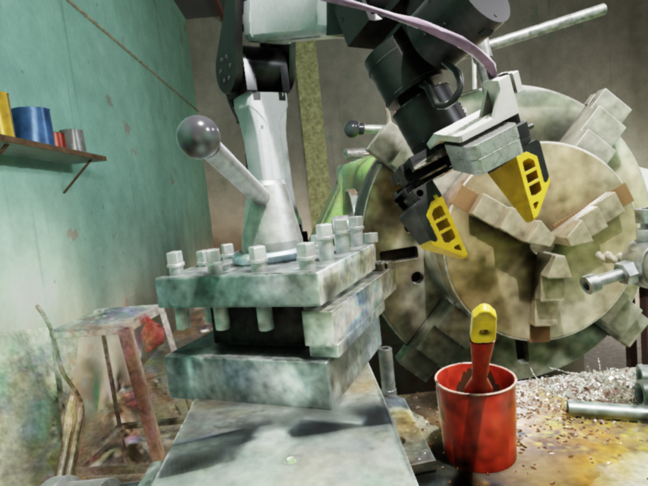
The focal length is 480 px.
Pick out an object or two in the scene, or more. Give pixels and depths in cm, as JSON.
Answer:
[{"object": "metal rod", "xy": [602, 10], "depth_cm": 53.7}, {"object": "stool", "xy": [128, 321], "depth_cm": 168.6}, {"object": "red cup", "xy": [486, 442], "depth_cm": 34.0}, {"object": "tool post lever", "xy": [268, 200], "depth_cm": 38.3}, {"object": "long metal cylinder", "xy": [624, 409], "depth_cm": 39.5}]

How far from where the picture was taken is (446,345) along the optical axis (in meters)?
0.61

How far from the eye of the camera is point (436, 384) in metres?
0.37

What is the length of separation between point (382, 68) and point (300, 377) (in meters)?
0.27

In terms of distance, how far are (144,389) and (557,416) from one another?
60.15 inches

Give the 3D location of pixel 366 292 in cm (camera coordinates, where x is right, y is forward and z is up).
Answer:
(3.4, 39.3, -4.0)

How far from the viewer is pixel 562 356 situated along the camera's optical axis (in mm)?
655

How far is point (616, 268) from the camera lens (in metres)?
0.38

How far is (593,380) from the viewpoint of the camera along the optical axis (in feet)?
1.55

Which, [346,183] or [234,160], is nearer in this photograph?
[234,160]

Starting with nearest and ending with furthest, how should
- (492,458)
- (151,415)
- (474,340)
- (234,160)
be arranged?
(474,340)
(234,160)
(492,458)
(151,415)

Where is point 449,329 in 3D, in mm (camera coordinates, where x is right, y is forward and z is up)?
(154, 591, -106)

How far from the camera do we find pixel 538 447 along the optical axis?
0.37 m

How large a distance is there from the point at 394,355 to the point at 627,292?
0.37m

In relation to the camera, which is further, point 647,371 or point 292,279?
point 647,371

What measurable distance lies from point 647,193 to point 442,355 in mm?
350

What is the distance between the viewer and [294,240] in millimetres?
389

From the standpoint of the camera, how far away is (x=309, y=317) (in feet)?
1.07
